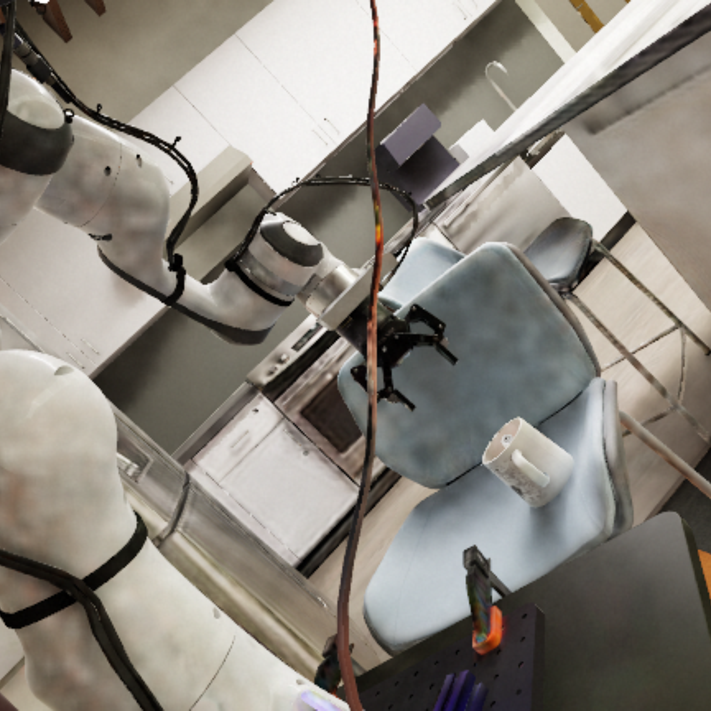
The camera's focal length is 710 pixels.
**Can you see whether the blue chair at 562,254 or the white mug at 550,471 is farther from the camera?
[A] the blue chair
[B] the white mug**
A

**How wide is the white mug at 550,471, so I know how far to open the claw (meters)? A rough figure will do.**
0.1 meters

